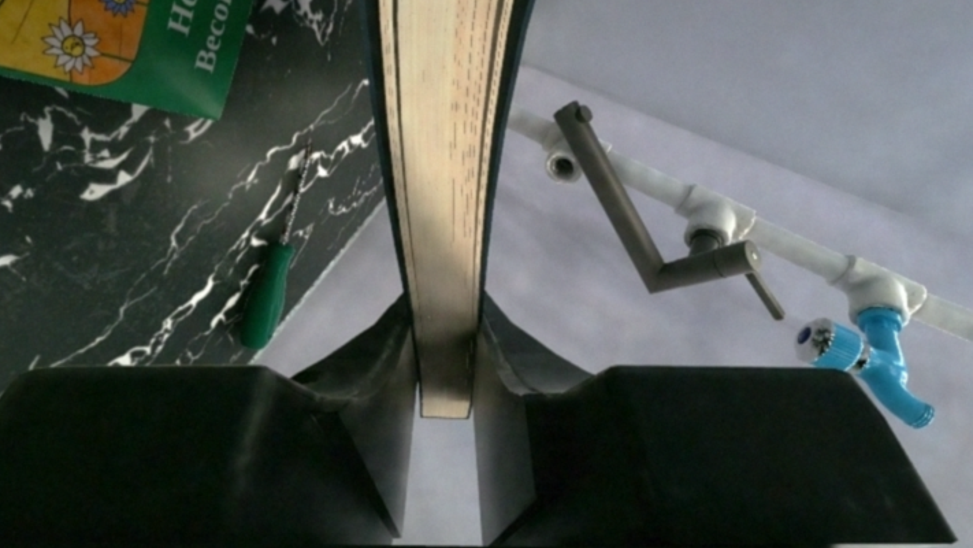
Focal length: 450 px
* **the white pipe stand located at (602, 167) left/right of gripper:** right
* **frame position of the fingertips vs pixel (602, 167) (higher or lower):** lower
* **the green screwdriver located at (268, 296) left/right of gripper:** left
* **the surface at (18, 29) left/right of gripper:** left
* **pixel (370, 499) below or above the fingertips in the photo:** below
